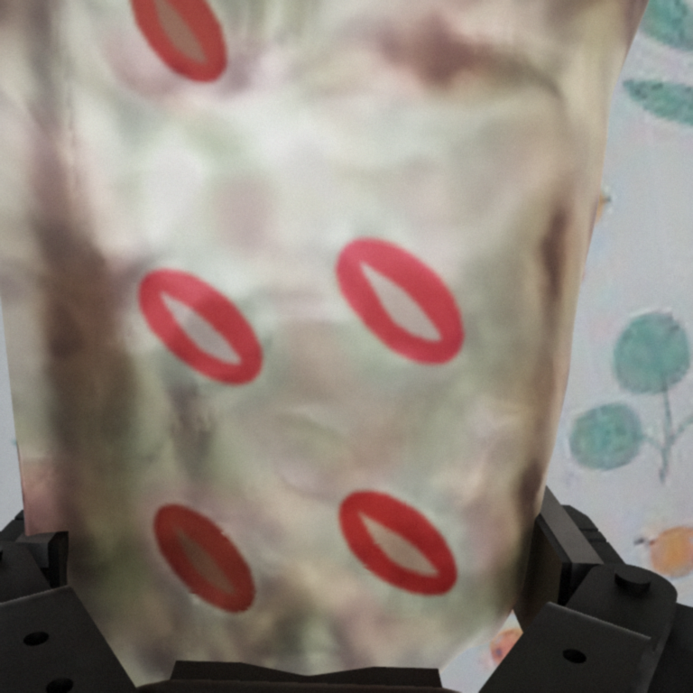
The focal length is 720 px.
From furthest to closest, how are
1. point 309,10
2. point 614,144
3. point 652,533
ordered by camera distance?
point 652,533
point 614,144
point 309,10

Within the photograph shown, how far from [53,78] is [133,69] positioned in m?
0.011

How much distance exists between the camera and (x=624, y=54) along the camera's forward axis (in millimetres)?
118

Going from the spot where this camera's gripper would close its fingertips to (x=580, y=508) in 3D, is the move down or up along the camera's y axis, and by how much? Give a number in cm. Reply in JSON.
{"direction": "down", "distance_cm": 3.7}

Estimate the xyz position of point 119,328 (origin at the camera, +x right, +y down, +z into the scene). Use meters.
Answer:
(-0.034, -0.003, 0.108)

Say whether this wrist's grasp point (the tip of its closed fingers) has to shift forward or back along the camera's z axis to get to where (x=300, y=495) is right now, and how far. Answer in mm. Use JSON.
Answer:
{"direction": "back", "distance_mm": 38}

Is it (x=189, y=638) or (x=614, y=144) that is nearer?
(x=189, y=638)

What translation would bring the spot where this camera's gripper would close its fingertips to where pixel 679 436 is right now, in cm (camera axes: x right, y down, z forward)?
(15.0, 0.5, 15.9)

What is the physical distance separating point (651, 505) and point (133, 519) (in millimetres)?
265

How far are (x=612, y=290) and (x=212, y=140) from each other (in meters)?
0.234

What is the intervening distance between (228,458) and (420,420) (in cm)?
3.1

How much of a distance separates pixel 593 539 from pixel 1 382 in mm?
258

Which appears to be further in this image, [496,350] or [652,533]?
[652,533]

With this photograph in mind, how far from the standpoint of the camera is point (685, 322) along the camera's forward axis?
30.0 cm

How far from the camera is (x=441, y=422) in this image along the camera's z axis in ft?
0.369

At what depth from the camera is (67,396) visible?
4.27 inches

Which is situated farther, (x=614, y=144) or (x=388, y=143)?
(x=614, y=144)

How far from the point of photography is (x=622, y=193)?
28.9 cm

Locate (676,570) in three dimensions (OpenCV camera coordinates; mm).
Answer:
(148, 101, 322)

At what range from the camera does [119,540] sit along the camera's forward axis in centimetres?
11.5

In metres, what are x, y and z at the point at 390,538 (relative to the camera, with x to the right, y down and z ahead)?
(0.007, 0.031, 0.116)

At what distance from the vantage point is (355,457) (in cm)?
11.2

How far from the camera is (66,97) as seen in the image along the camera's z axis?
0.331 feet

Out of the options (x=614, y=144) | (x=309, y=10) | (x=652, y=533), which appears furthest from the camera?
(x=652, y=533)

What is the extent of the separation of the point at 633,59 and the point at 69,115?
24.6cm

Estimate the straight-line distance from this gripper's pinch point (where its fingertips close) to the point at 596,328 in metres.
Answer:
0.191

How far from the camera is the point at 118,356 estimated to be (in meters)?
0.109
